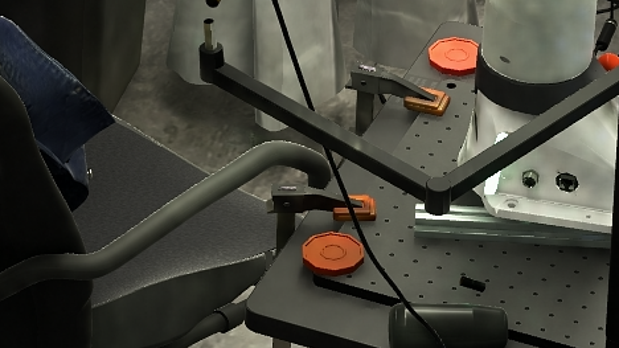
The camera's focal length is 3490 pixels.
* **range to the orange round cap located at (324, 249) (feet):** 11.4
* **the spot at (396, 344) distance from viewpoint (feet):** 11.0
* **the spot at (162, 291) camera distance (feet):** 12.4
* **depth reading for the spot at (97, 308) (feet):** 12.4
